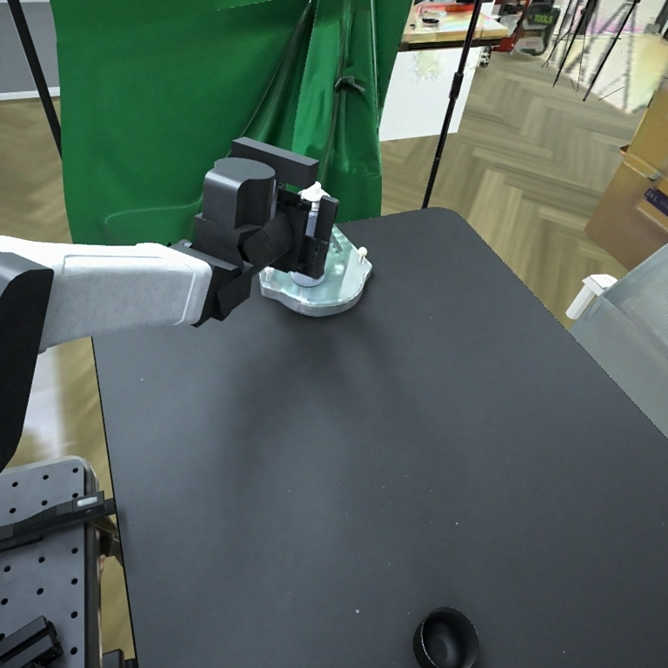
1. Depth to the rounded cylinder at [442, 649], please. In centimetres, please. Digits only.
48.5
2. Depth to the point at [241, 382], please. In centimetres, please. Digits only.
67.3
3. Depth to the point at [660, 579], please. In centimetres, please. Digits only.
55.2
